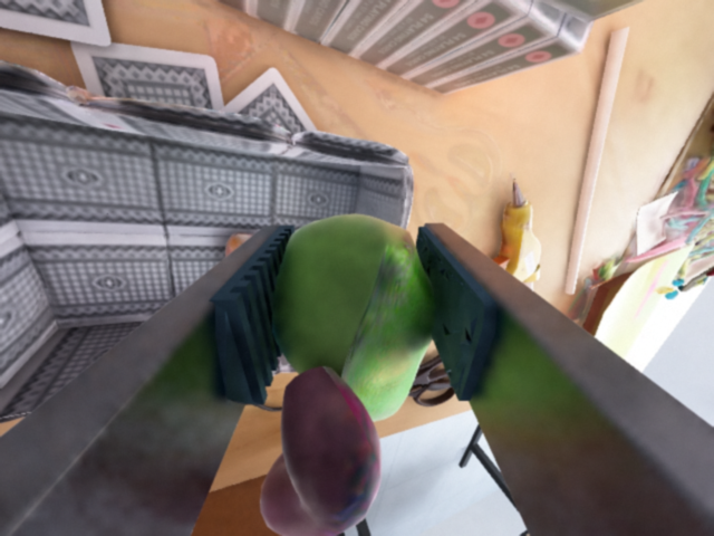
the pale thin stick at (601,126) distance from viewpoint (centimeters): 25
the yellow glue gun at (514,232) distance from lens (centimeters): 24
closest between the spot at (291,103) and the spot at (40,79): spot at (40,79)
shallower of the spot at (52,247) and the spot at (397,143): spot at (52,247)
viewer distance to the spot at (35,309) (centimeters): 13
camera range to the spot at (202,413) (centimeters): 3
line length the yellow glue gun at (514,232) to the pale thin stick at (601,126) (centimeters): 14
